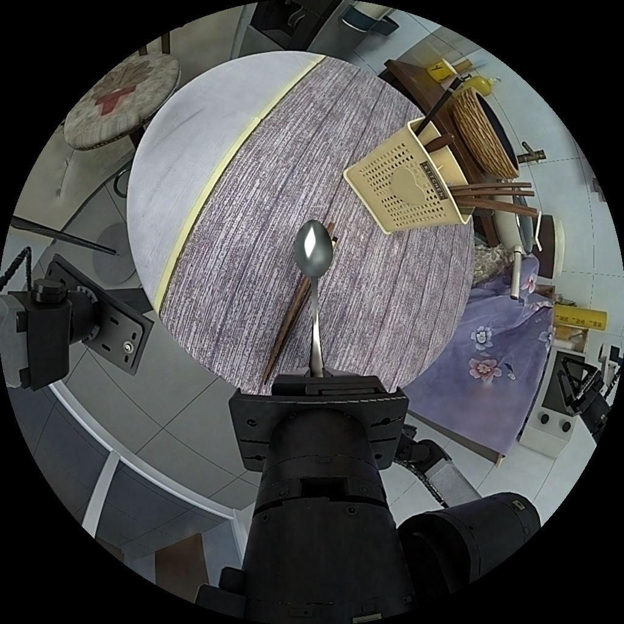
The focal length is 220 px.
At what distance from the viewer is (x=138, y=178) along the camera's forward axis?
7.35 inches

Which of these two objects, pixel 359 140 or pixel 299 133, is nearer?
pixel 299 133

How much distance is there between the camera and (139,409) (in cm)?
82.2

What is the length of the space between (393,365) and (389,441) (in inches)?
12.26

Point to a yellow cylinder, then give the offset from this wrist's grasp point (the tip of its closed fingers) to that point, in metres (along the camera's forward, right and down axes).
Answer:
(556, 318), offset (0.416, 1.304, -0.025)

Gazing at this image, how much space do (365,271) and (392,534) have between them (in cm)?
34.2

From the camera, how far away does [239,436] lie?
4.32 inches

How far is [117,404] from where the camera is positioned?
76.4 cm

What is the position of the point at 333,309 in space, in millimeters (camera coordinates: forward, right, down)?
(330, 32, -4)

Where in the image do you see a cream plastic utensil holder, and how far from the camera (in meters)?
[413, 177], 0.220 meters

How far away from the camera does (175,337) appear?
0.799 feet

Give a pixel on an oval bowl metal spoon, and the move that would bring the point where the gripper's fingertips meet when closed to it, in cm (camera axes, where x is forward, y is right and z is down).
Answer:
(320, 244), offset (-0.3, 0.4, -12.6)

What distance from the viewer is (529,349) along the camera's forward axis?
63.2cm

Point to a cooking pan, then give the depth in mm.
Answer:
[510,245], 543 mm

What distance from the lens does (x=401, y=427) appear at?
0.109 meters

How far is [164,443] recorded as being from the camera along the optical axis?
88.6 cm

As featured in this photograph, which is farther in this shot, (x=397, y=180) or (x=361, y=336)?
(x=361, y=336)

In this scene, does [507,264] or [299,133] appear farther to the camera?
[507,264]

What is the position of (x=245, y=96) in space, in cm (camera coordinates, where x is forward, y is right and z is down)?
(22.1, -11.0, -35.9)

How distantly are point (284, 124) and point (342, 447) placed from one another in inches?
16.04

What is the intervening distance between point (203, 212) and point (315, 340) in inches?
8.48

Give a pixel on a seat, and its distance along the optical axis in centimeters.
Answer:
(135, 144), 38.5 centimeters
